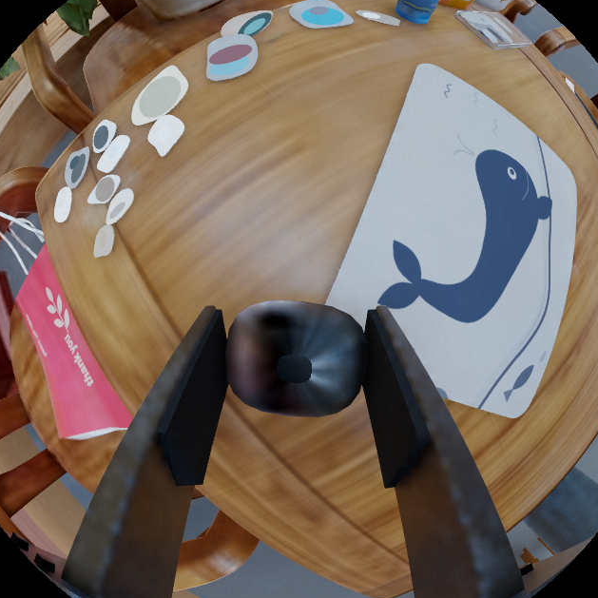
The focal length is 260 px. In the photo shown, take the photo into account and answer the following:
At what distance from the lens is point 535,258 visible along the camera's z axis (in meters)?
0.149

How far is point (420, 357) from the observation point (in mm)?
153

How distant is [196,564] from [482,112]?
56.8cm

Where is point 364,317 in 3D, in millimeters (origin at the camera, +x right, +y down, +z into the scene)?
(39, 11, 152)

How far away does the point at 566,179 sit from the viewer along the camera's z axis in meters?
0.144

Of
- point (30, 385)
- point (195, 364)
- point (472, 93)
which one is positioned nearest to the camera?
point (195, 364)

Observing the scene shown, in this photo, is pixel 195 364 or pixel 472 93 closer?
pixel 195 364

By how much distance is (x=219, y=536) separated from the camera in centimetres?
22.7

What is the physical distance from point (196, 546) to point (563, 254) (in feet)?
1.758

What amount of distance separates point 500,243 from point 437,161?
0.076 m

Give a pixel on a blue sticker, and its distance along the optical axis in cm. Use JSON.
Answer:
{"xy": [320, 13], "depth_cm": 14.0}

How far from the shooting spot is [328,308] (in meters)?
0.085

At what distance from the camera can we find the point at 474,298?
0.151m

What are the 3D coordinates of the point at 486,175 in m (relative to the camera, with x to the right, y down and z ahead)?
(0.142, -0.094, 0.147)

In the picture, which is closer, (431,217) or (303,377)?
(303,377)

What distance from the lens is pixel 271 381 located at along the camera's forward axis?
8.1 cm

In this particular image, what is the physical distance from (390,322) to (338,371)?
0.022 metres

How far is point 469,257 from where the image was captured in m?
0.150

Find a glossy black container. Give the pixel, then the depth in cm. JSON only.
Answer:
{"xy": [291, 373], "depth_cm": 8.0}
